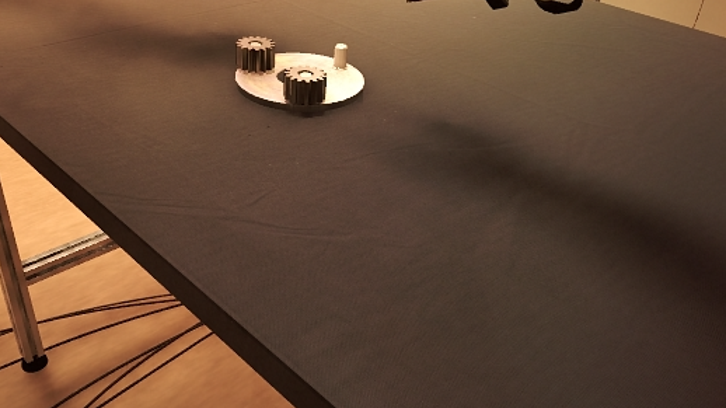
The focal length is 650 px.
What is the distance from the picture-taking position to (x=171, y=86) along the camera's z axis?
26.18 inches

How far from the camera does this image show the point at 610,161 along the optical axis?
60.8 centimetres

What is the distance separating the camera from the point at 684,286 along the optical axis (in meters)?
0.463

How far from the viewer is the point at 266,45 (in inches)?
27.05

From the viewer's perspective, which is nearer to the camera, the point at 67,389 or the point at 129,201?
the point at 129,201

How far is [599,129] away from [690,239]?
0.601 ft

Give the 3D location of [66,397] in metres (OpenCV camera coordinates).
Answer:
(-0.637, 0.416, 1.398)

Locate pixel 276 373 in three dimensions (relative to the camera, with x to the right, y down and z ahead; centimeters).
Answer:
(-5.1, 10.0, 38.5)

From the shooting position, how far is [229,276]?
430 millimetres

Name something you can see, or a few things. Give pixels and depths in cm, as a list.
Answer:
- silver carrier plate [252, 87]: 66.0 cm

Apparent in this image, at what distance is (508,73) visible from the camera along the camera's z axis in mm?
771

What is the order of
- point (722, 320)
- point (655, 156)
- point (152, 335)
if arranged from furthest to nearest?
1. point (152, 335)
2. point (655, 156)
3. point (722, 320)

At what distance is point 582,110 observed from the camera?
2.300 feet

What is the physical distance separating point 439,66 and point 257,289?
17.39 inches

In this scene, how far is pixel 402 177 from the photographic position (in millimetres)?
554

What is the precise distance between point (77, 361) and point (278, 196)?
119.7 centimetres

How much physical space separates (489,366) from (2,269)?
3.942 feet

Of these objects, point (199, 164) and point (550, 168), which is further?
point (550, 168)
